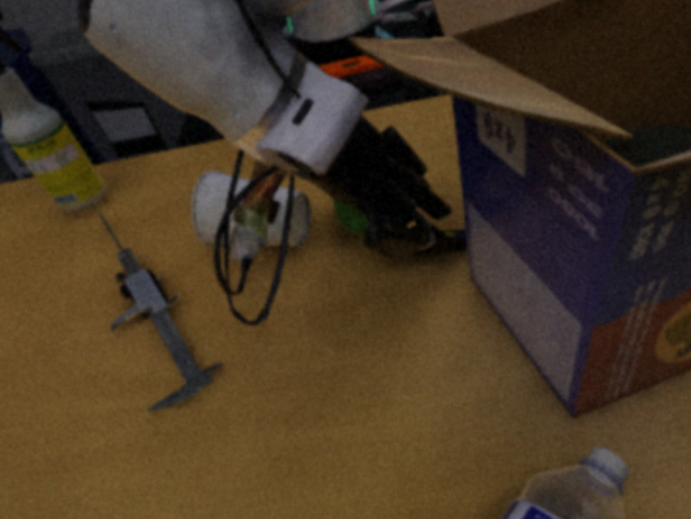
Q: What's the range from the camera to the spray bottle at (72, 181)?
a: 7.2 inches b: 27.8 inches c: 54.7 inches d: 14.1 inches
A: b
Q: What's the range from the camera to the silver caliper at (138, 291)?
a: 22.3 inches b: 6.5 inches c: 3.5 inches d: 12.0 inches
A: a
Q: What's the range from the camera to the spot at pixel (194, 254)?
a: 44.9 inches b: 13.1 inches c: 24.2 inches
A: c
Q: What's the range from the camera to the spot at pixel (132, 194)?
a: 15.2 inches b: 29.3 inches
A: b
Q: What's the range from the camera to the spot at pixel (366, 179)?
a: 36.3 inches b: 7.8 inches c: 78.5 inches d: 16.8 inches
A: d
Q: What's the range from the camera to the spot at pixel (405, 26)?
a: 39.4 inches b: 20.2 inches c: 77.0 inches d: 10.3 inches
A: a
